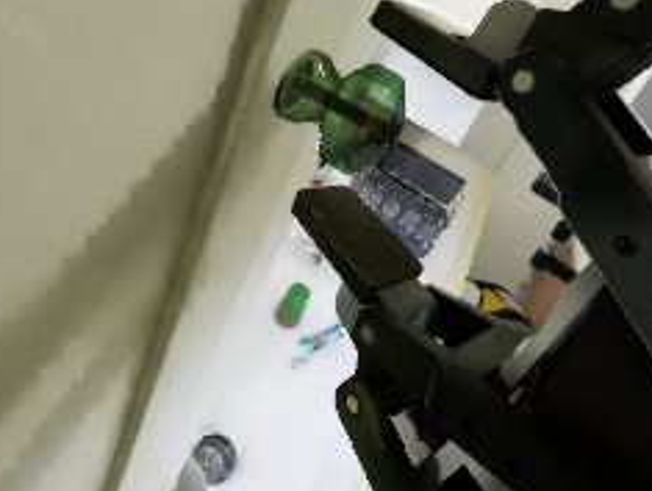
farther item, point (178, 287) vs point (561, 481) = point (178, 287)
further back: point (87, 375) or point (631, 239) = point (87, 375)
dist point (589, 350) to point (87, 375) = 0.130 m
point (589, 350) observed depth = 0.077 m
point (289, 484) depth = 1.002 m
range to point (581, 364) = 0.078 m
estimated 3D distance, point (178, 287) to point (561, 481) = 0.112 m
